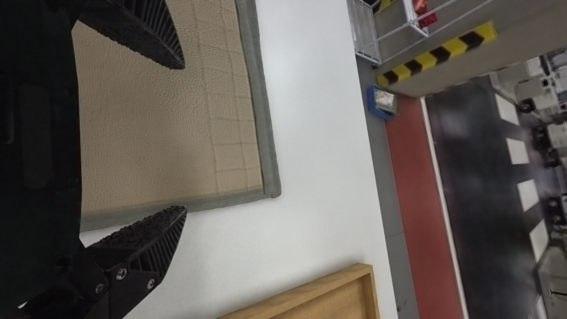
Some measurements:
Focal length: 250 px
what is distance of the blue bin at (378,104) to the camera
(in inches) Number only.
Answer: 77.4
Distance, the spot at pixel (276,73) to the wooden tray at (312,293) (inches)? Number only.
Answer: 11.2
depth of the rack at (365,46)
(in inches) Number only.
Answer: 69.5
